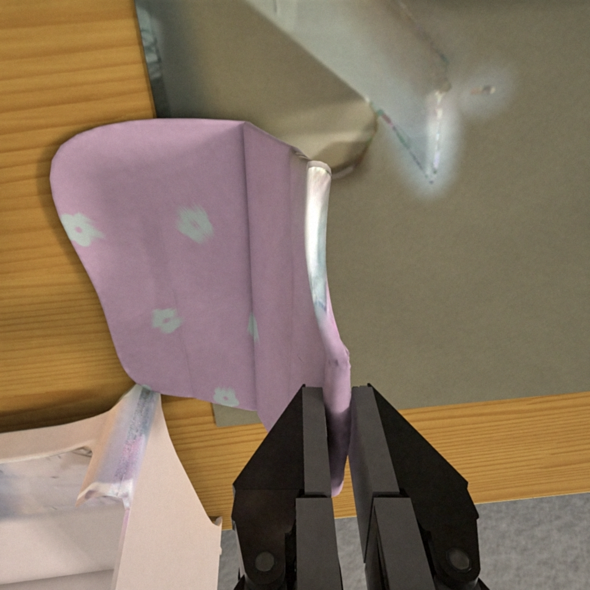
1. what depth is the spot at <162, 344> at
Around 23.1 cm
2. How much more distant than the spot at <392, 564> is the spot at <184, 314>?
Around 14.2 cm
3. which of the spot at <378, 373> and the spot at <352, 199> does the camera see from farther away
The spot at <378, 373>
